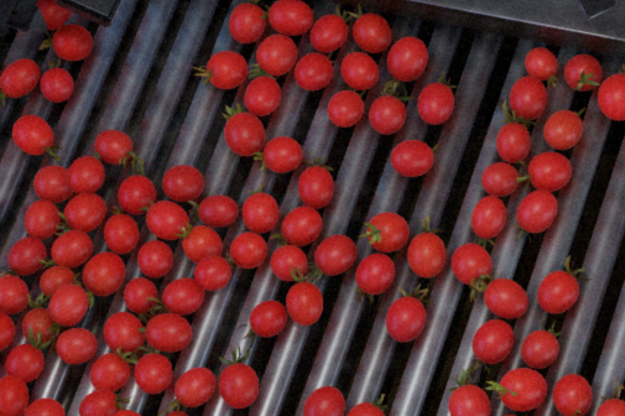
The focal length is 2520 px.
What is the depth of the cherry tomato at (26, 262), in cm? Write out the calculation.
True size ≈ 2.3 cm
Edges: (12, 248), (35, 271)
Size in the image = sqrt((35 - 12)^2 + (271 - 248)^2) = 33 px
Depth = focal length * true size / size in the image = 2520 * 2.3 / 33 = 175.6 cm
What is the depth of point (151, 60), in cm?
185.8
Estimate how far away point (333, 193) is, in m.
1.766
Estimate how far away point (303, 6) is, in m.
1.818
